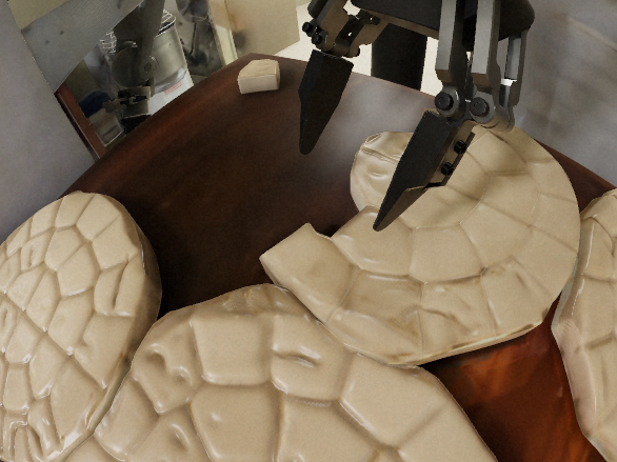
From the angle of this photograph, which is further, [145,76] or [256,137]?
[145,76]

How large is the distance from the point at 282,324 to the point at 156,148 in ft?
0.83

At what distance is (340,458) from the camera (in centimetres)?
11.3

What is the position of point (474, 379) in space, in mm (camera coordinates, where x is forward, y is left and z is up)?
(146, -98, -88)

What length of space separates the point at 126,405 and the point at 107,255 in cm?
10.8

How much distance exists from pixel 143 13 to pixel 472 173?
635 mm

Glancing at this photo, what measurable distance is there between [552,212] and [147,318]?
0.30 meters

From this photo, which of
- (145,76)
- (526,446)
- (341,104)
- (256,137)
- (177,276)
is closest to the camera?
(526,446)

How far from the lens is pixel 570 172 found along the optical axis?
229 millimetres

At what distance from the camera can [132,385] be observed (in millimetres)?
140

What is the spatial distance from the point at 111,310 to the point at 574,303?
11.85 inches

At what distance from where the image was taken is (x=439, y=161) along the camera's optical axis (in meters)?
0.10

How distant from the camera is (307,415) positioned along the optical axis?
12.7 centimetres

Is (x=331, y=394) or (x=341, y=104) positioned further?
(x=341, y=104)

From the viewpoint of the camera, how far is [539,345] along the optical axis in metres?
0.15

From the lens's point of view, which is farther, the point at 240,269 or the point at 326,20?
the point at 240,269

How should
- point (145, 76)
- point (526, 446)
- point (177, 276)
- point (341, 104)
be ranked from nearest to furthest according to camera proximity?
point (526, 446) < point (177, 276) < point (341, 104) < point (145, 76)

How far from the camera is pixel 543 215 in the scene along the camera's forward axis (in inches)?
7.00

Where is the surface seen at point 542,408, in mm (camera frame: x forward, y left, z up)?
(125, -144, -110)

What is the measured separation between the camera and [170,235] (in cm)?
22.8

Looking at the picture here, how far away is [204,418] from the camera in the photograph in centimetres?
12.9

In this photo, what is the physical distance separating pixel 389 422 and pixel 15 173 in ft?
1.39

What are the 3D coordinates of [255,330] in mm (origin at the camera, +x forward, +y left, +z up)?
(154, 28, -53)
